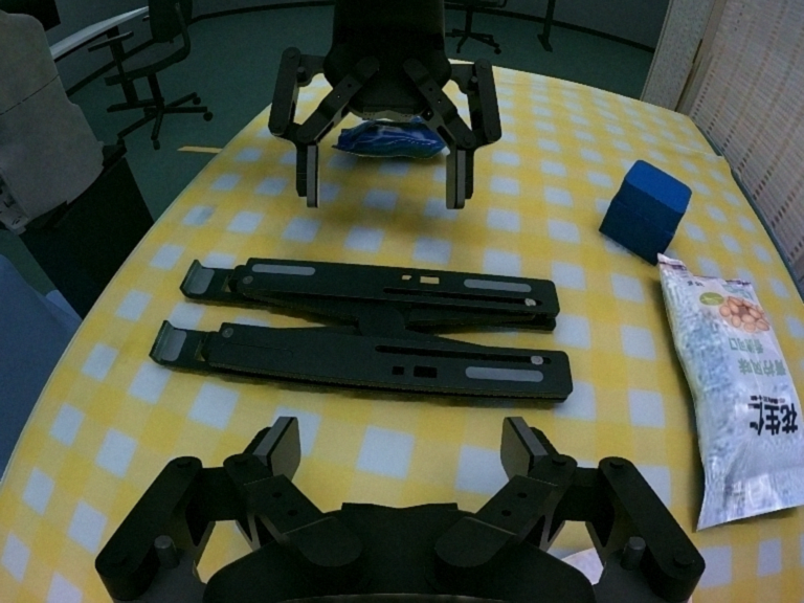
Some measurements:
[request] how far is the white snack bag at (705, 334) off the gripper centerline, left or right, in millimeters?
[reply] 211 millimeters to the right
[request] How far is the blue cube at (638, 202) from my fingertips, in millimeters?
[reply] Approx. 268 millimeters
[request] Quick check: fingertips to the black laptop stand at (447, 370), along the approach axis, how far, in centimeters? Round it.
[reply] Approx. 6 centimeters
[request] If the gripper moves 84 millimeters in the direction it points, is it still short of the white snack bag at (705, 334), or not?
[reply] No
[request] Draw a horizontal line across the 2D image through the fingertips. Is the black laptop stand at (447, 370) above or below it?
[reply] Above
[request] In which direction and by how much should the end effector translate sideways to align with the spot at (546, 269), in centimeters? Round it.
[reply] 11 centimeters to the right
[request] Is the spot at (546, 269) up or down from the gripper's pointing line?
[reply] Up
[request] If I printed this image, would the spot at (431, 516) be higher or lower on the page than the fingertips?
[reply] Lower
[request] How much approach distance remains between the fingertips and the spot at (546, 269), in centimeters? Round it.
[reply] Approx. 14 centimeters
